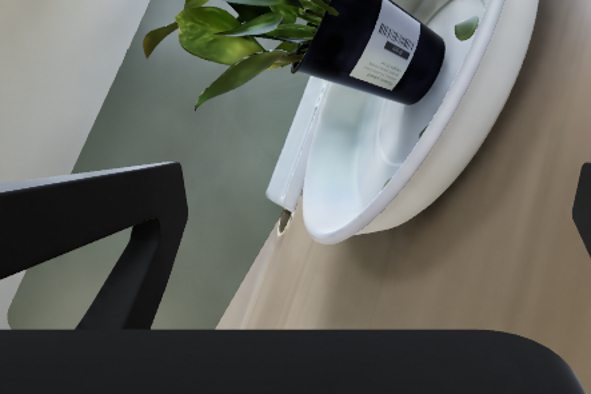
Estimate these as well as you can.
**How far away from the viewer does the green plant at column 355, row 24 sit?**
Around 31.4 cm.

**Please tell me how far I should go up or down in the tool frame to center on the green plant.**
Around 0.4 cm up, I think.

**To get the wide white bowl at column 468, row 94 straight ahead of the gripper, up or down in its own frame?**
In gripper coordinates, the vertical direction toward the wide white bowl at column 468, row 94 is down.

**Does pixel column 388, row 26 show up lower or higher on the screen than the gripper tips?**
In the image, pixel column 388, row 26 appears higher than the gripper tips.

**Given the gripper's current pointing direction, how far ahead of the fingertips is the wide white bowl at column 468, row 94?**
It's 12.3 cm.

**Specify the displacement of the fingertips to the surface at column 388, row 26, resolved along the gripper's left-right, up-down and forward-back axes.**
Travel 2.4 cm to the right, 0.2 cm up and 24.1 cm forward.

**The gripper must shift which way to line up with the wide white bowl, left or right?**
For the wide white bowl, it's right.

